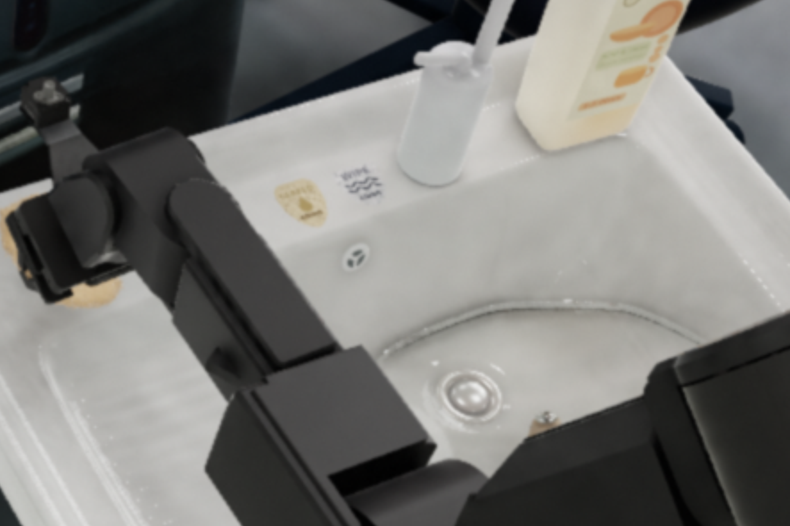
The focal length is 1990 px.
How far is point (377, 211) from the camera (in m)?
1.588
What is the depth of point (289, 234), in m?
1.549
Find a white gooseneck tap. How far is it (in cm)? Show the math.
Position in the image: (453, 123)
Edge pixels: (412, 103), (476, 124)
Apparent size = √((476 − 412)² + (124 − 103)²) = 67 px
Actual size ≈ 5.4 cm
Distance from the camera = focal length × actual size / apparent size = 1990 × 5.4 / 67 = 160.4 cm
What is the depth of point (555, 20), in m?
1.600
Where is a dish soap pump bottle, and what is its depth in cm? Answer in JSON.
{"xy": [610, 65], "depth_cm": 160.7}
